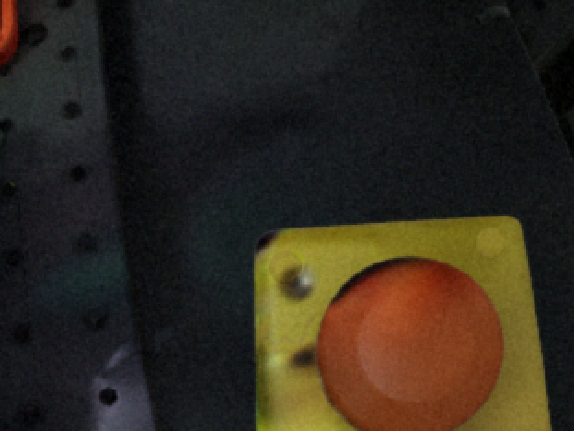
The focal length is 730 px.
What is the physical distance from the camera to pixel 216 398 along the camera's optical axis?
22.3cm

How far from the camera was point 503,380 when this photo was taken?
0.554 feet

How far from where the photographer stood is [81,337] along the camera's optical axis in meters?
0.220

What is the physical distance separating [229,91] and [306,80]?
0.093 ft

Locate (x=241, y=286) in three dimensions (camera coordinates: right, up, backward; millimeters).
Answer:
(-15, -23, -237)

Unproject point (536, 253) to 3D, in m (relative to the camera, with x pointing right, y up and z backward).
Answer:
(0.085, -0.012, -0.239)

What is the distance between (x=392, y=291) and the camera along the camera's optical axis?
144 millimetres

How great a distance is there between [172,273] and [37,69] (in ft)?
0.310

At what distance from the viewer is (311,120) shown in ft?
0.852

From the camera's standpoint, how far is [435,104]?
0.262m

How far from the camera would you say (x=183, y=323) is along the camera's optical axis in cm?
23.3

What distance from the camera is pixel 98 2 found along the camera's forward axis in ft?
0.915
